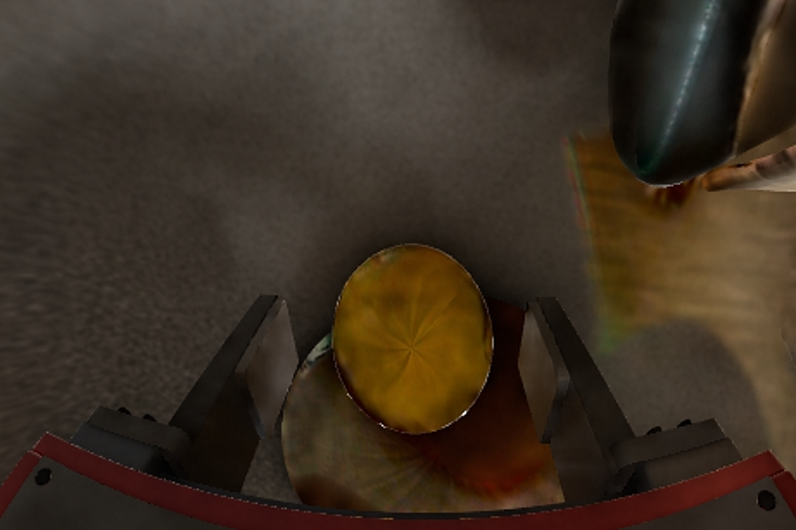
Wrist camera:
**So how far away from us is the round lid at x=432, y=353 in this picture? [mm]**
145 mm

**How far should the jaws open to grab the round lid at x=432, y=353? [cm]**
6.1 cm

